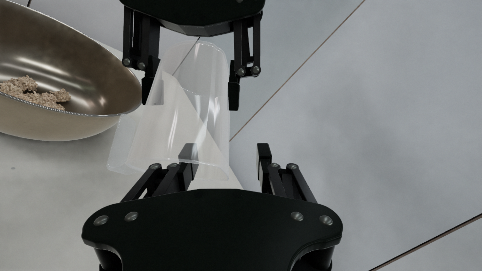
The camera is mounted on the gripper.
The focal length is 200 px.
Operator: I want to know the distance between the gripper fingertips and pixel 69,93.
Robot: about 360 millimetres
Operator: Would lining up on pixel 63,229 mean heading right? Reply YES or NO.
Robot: NO
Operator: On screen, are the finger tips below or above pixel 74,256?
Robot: above
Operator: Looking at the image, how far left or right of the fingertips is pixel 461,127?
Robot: right by 366 millimetres
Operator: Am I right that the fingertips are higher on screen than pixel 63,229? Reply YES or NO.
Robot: YES
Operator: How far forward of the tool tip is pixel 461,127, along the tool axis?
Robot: about 177 millimetres
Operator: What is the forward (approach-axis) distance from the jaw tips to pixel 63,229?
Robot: about 34 millimetres
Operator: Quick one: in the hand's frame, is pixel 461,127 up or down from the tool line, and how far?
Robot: down by 48 millimetres
